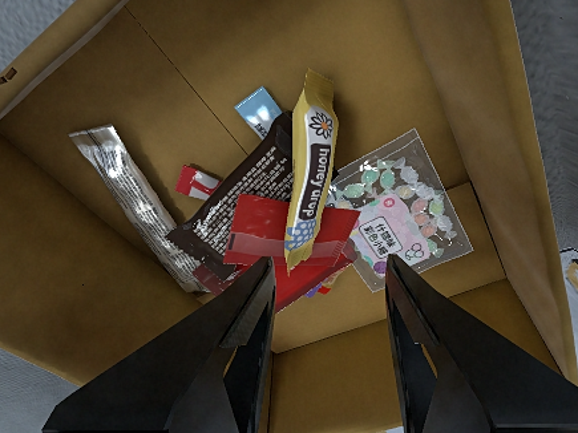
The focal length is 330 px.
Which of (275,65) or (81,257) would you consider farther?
(81,257)

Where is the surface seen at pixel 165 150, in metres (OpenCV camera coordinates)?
(-0.081, -0.045, 0.233)

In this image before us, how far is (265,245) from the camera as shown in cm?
21.9

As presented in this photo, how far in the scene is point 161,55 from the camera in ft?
0.640

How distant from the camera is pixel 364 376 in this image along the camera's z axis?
300 mm

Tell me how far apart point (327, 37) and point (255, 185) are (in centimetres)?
9.3

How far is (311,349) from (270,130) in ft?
0.817

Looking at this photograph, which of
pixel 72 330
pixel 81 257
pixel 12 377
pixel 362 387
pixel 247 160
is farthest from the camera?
pixel 12 377

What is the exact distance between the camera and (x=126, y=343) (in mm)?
252

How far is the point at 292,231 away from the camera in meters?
0.191

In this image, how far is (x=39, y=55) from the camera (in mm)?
98

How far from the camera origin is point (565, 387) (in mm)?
53

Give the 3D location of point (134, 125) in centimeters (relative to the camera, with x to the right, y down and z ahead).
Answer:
(-9.7, -5.9, 22.5)

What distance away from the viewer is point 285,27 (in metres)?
0.176

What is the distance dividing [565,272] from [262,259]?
0.337 m

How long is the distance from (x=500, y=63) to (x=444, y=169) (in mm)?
140

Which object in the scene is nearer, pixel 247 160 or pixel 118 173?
pixel 247 160
